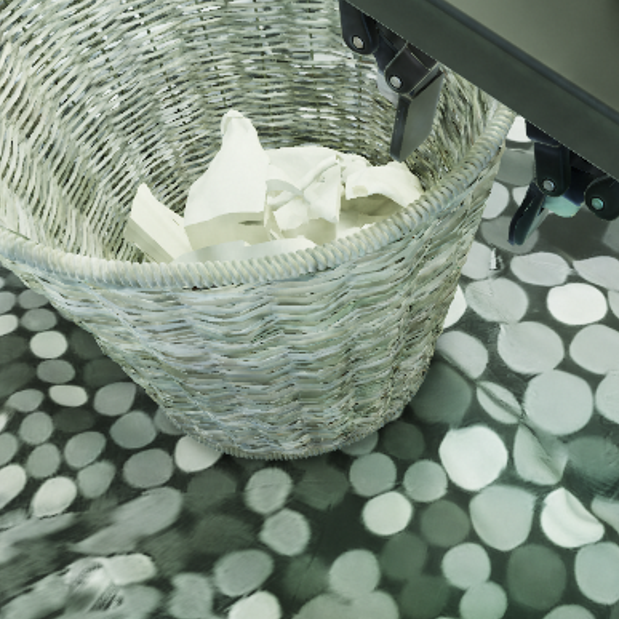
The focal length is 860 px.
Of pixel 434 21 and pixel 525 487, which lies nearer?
pixel 434 21

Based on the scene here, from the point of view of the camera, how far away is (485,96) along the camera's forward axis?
1.355 ft

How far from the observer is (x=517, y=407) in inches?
21.83

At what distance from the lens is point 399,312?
390 millimetres

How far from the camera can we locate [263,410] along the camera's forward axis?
1.470 feet

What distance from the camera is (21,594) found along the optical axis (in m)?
0.544

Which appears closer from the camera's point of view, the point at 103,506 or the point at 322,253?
the point at 322,253

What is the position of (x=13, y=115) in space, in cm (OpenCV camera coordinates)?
(-14.7, -9.8, 45.7)

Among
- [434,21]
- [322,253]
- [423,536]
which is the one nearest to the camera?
[434,21]

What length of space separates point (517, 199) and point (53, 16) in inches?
14.19

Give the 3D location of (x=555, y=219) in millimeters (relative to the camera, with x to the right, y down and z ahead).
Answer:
(193, -70, 651)

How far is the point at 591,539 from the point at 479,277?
0.646 feet

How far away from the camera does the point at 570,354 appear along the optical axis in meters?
0.566

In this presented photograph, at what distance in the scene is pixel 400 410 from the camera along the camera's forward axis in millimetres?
553

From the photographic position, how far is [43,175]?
48.3 cm

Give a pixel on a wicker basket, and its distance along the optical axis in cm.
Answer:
[325, 347], 38.4 cm

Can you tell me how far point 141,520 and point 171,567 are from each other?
3.5 cm

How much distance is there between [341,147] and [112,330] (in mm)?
263
